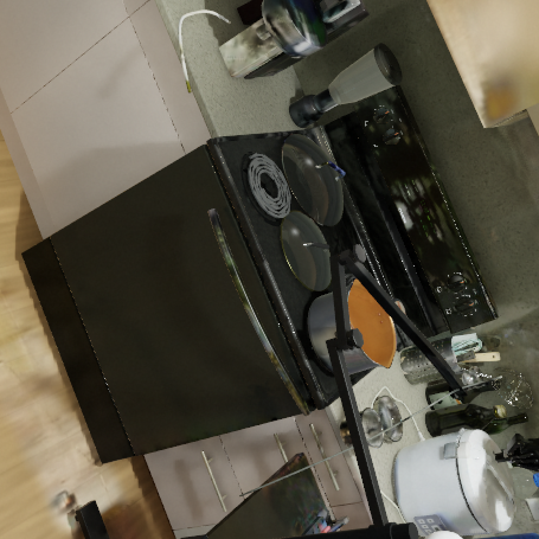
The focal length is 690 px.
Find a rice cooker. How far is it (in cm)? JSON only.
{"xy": [473, 482], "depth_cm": 178.0}
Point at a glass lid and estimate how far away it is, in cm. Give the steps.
Position in the image: (303, 248)
Opposite edges: (288, 214), (326, 290)
Apparent size = √((326 − 288)² + (290 − 214)²) = 85 px
Physical size ≈ 24.3 cm
Distance = focal length × physical size / apparent size = 690 × 24.3 / 85 = 197.3 cm
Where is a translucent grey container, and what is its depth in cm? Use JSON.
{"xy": [342, 92], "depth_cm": 215.5}
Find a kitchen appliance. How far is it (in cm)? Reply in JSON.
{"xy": [286, 24], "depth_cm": 186.2}
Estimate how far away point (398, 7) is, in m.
2.191
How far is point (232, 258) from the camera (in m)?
1.785
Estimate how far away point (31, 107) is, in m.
2.386
